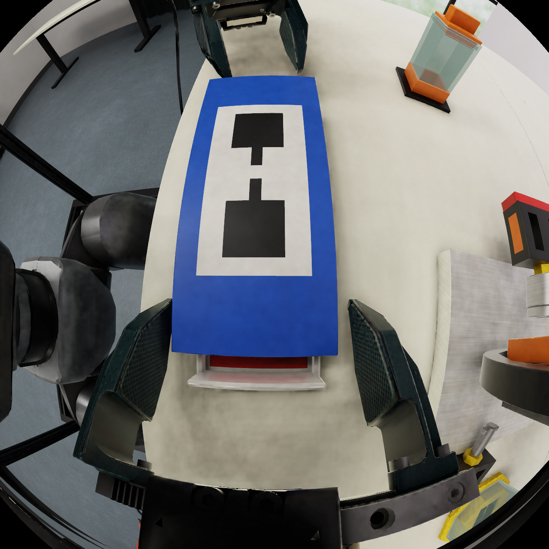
<question>I need the actual distance from the sleeve near <266, 130> to the clear container near <435, 70>, not the on-screen one.</question>
<answer>The distance is about 162 millimetres.</answer>
<question>Please tell me the depth of the sleeve near <266, 130> as seen from the camera.</question>
<answer>Approximately 102 millimetres.</answer>
<question>What's the range from the camera to the spot at <266, 140>?</question>
<answer>Estimated at 101 millimetres.</answer>
<question>Pick the nearer of the clear container near <435, 70> and the spot at <253, 52>.</question>
<answer>Closer: the clear container near <435, 70></answer>
<question>From this vantage point, how far off is the spot at <218, 206>?</question>
<answer>Roughly 95 millimetres.</answer>
<question>If you measured from the camera, would the spot at <76, 387> or the spot at <368, 288> be closer?</question>
<answer>The spot at <368, 288>, it seems.</answer>
<question>If I'm looking through this camera, how far away is the spot at <114, 205>?</question>
<answer>227 millimetres from the camera.</answer>
<question>depth from camera for the spot at <461, 293></question>
<answer>106 millimetres.</answer>
